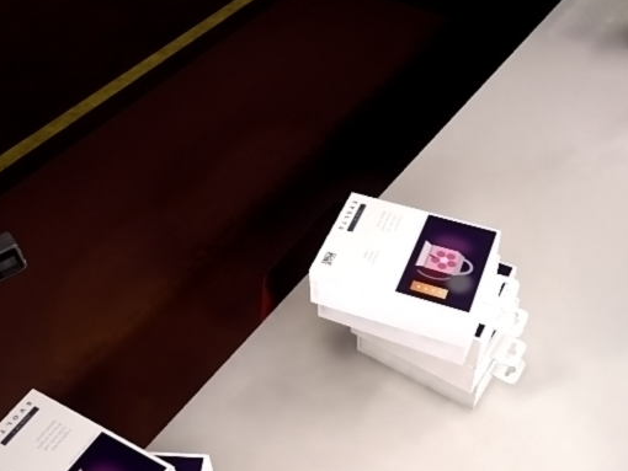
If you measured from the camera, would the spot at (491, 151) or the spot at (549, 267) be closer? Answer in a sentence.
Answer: The spot at (549, 267) is closest.
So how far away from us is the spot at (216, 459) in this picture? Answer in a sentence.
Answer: It's roughly 0.89 meters from the lens.
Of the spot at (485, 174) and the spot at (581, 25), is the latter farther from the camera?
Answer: yes
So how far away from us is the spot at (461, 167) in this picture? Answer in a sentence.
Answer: I'd estimate 1.22 meters.
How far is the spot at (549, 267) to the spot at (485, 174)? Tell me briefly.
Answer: About 0.21 meters, straight-line.
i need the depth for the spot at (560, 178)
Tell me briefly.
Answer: Estimated at 1.20 meters.
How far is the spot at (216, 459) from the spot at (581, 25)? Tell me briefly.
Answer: 1.10 meters or so.
